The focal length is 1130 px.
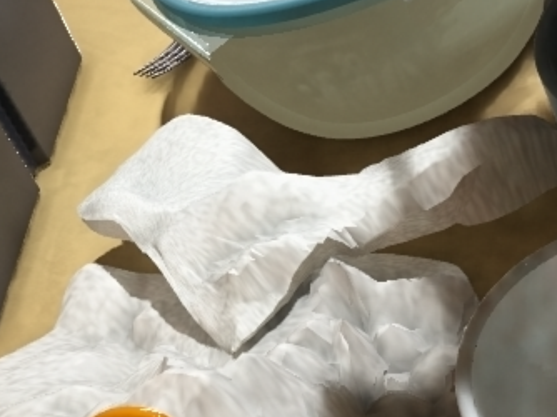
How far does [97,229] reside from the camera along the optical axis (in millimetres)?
417

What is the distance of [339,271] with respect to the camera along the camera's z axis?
1.146 feet

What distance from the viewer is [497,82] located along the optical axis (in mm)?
443

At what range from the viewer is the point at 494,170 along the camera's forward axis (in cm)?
34.5

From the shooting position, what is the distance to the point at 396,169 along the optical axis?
0.353 meters

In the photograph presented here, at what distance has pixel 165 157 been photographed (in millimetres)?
416

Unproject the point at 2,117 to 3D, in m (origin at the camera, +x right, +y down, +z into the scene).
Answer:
(-0.123, -0.040, 0.498)

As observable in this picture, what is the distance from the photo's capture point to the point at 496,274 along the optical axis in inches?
14.73

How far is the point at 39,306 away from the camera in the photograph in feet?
1.483

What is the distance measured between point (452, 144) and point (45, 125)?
243mm

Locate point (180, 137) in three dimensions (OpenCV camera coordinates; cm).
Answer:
(-3.6, -2.6, 41.5)

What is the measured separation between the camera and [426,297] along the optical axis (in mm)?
358

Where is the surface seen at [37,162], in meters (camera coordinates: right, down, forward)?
(-0.112, -0.021, 0.520)
